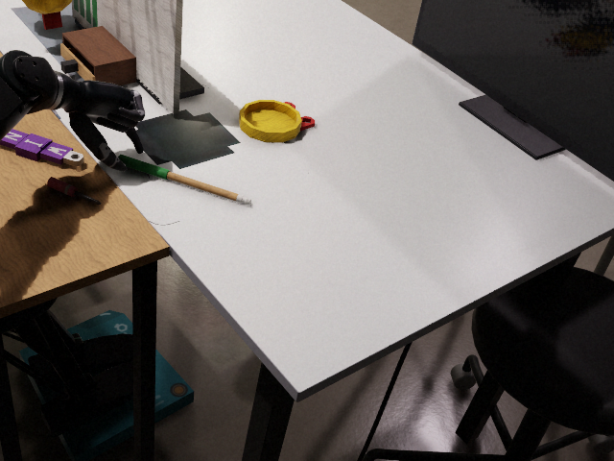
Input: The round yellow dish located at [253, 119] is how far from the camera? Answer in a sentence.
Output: In camera coordinates, the round yellow dish located at [253, 119] has a depth of 1359 mm.
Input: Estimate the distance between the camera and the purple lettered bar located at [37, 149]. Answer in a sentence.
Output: The distance from the camera to the purple lettered bar located at [37, 149] is 1190 mm.
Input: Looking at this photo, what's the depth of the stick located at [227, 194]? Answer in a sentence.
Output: From the lens, the stick located at [227, 194] is about 1177 mm away.
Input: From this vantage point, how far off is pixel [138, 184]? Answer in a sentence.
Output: Along the camera's viewing axis, pixel [138, 184] is 1183 mm out.
